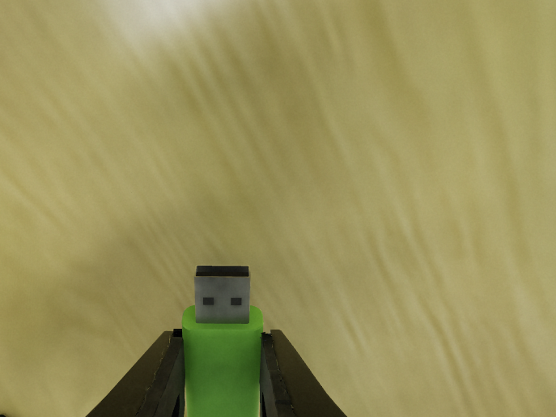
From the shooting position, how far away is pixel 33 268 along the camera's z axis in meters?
0.136

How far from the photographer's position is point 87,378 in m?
0.160

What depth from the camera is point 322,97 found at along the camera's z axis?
11.9 centimetres

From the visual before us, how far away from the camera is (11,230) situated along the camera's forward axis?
0.128 m

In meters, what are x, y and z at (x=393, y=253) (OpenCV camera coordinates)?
(0.039, 0.015, 0.144)

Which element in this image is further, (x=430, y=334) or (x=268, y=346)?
(x=430, y=334)

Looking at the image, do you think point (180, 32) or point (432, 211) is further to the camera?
point (432, 211)

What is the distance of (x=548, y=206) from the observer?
0.462 ft

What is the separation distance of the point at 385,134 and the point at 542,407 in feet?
0.463

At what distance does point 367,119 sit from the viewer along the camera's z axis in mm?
123

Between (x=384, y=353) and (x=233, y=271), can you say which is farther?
(x=384, y=353)

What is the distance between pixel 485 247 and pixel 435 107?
5.4 centimetres

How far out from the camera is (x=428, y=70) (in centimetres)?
11.8

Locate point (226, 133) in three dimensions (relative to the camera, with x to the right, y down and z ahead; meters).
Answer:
(-0.016, -0.023, 0.121)

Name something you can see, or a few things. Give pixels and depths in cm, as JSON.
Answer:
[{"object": "green usb drive", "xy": [227, 384], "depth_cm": 9.5}]

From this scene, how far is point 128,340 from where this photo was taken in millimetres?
153

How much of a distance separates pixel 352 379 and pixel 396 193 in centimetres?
8.2

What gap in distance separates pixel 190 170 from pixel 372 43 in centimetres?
6.5
